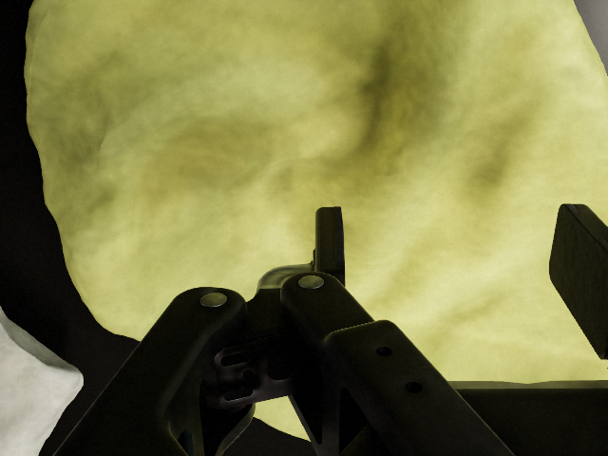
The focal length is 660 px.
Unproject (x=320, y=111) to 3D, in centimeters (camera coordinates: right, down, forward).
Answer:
(0.5, -3.2, 18.3)

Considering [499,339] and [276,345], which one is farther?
[499,339]

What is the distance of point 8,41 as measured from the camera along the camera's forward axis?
206 millimetres

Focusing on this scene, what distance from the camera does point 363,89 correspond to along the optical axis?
7.19 inches

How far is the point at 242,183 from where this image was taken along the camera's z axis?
7.02 inches

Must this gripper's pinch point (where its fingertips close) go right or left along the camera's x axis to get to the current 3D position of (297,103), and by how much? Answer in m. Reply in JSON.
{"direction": "left", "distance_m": 0.039}

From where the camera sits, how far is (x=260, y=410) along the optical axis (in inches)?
8.44

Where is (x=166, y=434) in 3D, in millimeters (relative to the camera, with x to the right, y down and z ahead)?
(-19, 29, 91)

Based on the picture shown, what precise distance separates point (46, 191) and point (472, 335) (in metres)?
0.143

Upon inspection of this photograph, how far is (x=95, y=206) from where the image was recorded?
0.167 m

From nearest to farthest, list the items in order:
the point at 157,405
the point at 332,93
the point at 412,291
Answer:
the point at 157,405 → the point at 332,93 → the point at 412,291

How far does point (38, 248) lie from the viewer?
238mm

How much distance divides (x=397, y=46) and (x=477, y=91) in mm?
24

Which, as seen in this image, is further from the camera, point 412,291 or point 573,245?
point 412,291

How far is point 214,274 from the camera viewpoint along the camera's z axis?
0.204 metres

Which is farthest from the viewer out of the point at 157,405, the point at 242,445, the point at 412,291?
the point at 242,445

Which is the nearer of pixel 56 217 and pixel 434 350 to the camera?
pixel 56 217

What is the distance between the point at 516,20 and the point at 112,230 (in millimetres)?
115

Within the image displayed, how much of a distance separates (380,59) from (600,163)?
71mm

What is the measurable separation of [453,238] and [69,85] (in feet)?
0.393

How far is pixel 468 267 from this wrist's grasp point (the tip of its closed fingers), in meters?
0.042

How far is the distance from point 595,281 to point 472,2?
0.071 meters

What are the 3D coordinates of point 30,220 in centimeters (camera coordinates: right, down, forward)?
(-9.6, -0.2, 23.3)

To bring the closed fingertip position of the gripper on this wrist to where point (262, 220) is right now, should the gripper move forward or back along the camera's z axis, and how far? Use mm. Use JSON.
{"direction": "forward", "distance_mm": 23}

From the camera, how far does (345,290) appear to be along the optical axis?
12.4 cm

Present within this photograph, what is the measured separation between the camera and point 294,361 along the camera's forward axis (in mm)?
126

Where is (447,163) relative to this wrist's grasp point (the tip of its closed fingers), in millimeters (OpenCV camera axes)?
(3, -19, 13)
